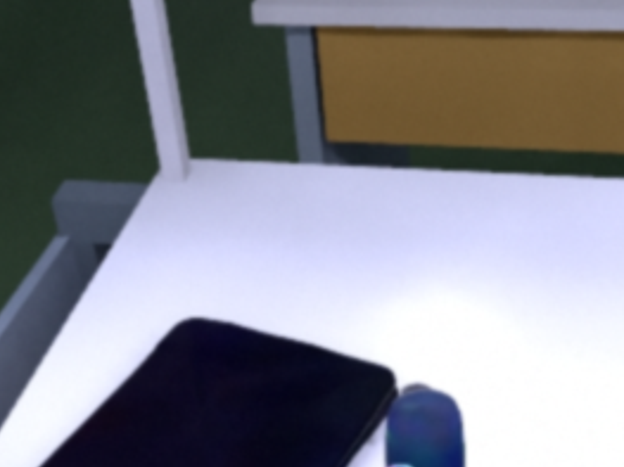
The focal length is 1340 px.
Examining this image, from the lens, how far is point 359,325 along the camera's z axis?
0.988 m

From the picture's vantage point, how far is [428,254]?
105.7cm

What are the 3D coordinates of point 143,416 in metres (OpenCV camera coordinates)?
(-0.113, 0.122, 0.885)

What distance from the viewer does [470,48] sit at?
149.0 cm

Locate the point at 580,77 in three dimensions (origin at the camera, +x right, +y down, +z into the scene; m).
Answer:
(0.290, -0.168, 1.478)

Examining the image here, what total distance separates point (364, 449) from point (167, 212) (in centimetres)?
34.8

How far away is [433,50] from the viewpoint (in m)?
1.502

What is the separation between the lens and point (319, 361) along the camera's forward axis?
3.000 feet

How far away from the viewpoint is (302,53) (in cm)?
155.3

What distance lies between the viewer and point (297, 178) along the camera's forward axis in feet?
3.835

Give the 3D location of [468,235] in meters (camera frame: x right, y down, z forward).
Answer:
(0.124, 0.003, 1.074)

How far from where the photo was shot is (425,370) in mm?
939

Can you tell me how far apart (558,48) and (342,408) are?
2.338 ft

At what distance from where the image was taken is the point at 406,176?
1.156 metres
